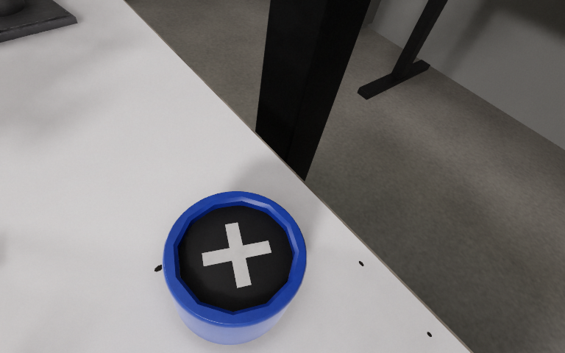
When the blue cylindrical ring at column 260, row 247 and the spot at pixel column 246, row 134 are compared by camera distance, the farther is the spot at pixel column 246, row 134.
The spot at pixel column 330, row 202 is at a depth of 1127 millimetres.
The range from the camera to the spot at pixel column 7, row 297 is 137 millimetres.
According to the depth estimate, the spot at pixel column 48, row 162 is 184 millimetres from the camera.
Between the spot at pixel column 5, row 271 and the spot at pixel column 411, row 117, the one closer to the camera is the spot at pixel column 5, row 271.
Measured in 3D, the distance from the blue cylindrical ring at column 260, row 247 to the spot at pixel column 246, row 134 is 114 millimetres.
